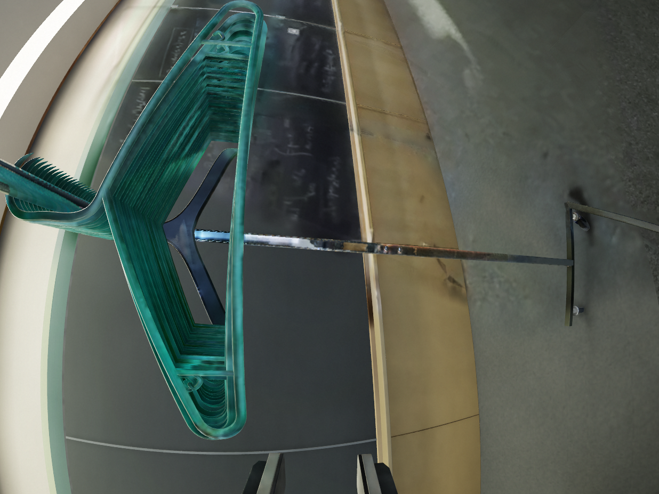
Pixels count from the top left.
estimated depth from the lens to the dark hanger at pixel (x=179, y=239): 22.2 in.
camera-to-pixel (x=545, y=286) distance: 51.5 in.
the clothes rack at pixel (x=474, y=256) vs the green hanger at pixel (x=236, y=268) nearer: The green hanger.
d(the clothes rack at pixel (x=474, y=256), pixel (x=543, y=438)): 44.6 in.
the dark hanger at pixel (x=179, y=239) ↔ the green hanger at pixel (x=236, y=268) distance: 14.9 in.
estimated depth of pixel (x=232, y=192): 64.4 in.
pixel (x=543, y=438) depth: 45.0 in.
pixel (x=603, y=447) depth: 32.6 in.
